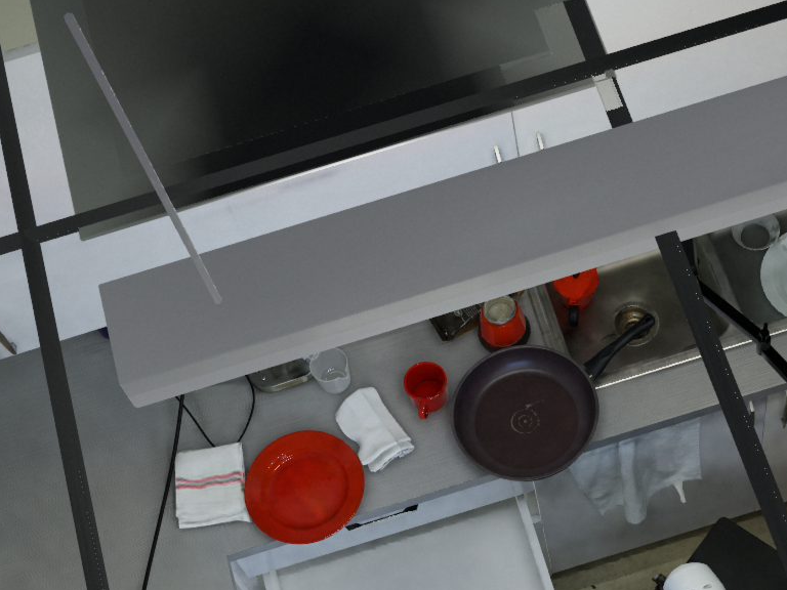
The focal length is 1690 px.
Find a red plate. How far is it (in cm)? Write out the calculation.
Pixel: (288, 504)
Endpoints: (244, 487), (364, 487)
Size in pixels = 364 - 244 = 120 px
Physical size ≈ 25.9 cm
Depth = focal length * physical size / size in pixels = 1690 * 25.9 / 120 = 364.8 cm
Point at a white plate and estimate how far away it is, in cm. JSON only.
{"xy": [786, 265], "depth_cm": 389.5}
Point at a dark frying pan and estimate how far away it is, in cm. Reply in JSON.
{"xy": [529, 413], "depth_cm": 360.3}
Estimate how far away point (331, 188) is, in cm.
304.0
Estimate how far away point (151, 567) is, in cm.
355.0
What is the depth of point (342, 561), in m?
3.917
